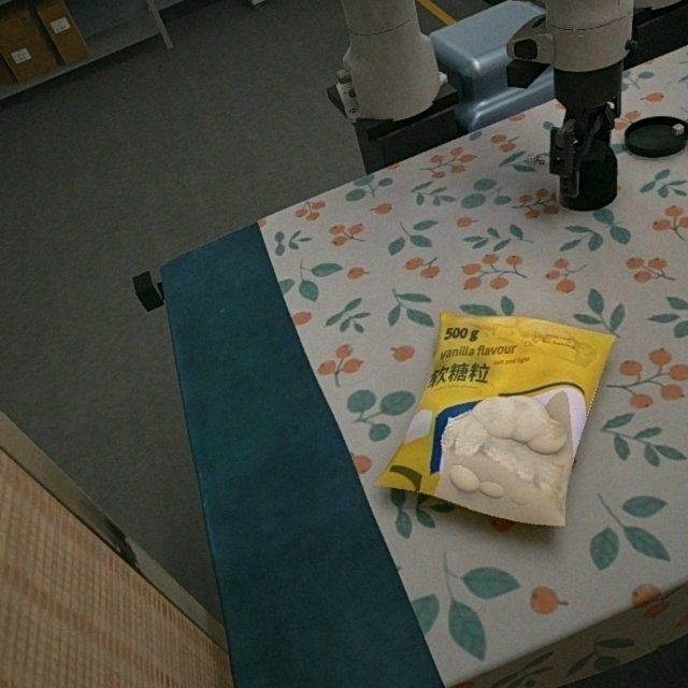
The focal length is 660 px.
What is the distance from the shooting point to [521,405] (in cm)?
60.8

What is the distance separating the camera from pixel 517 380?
25.05 inches

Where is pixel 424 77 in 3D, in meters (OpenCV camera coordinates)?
(0.132, -0.437, 1.079)

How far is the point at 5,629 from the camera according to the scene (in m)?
0.383

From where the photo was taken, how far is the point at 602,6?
66.5 centimetres

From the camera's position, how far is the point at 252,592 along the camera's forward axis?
23.93 inches

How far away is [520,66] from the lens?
75.6cm

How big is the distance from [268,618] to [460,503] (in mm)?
200

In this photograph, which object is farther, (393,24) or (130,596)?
(393,24)

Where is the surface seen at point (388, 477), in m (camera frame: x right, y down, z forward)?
(0.042, 0.126, 0.616)

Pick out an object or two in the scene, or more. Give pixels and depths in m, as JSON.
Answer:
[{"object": "yellow marshmallow bag", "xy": [486, 432], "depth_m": 0.598}]

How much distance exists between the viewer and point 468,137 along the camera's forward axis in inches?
40.60

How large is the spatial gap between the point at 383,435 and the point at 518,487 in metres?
0.172

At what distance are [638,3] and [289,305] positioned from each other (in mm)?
839

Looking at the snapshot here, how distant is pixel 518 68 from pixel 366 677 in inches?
25.76

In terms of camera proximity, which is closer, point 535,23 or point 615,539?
point 615,539

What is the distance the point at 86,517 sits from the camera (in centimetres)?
52.6

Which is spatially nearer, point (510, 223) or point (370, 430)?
point (370, 430)
